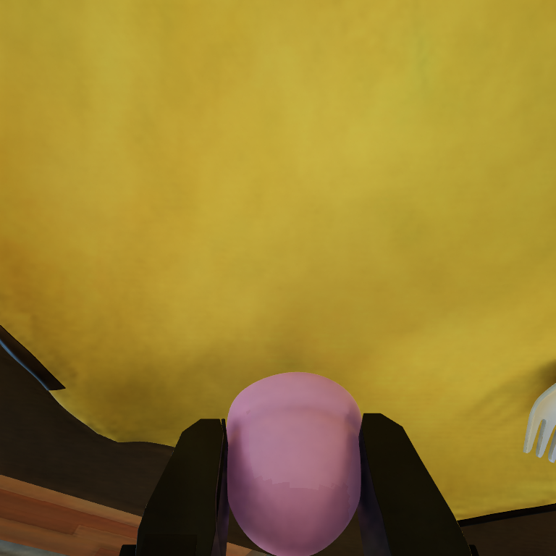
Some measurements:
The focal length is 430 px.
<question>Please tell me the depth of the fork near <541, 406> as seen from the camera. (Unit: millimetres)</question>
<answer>154 millimetres from the camera.</answer>
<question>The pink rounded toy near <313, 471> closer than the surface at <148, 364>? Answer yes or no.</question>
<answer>Yes.</answer>
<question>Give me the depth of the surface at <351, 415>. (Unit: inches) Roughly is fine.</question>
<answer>Its depth is about 5 inches.</answer>
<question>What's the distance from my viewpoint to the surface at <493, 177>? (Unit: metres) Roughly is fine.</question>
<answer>Looks like 0.12 metres.</answer>
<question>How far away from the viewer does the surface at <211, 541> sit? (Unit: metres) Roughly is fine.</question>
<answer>Its depth is about 0.09 metres.</answer>
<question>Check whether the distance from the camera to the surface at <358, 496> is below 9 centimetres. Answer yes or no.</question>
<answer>No.</answer>
